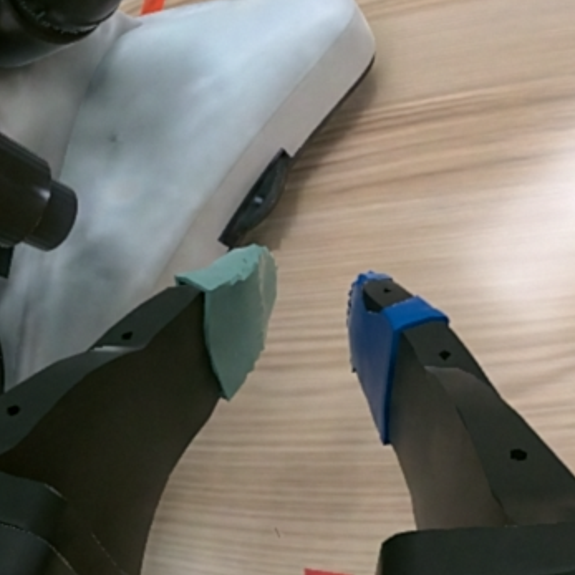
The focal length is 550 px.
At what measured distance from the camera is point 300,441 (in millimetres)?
199

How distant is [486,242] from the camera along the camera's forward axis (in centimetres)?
18.5

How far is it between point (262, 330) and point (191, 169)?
92mm

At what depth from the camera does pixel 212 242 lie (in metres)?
0.20

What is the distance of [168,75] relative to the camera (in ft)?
0.64

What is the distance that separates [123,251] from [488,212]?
5.16 inches

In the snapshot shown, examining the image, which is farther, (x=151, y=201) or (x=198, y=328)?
(x=151, y=201)

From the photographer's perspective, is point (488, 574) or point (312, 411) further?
point (312, 411)

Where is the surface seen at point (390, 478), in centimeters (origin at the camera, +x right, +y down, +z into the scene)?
(3.4, 6.7, 18.2)

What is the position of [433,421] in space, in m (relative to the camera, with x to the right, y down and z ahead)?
(0.020, 0.019, 0.075)

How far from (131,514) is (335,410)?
12.1 cm

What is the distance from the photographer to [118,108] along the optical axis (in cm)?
19.4

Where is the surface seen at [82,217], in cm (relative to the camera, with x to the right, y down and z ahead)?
(-7.4, -2.4, 18.7)

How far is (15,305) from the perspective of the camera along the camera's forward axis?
179 mm

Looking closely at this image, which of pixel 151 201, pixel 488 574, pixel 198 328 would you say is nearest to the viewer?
pixel 488 574

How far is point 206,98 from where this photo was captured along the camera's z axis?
191 millimetres

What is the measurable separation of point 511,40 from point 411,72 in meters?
0.04

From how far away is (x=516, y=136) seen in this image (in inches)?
7.43

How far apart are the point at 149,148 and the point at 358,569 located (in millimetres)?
169

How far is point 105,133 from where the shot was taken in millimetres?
192

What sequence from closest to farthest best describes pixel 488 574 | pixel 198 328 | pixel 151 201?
1. pixel 488 574
2. pixel 198 328
3. pixel 151 201

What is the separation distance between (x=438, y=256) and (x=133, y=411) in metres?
0.14
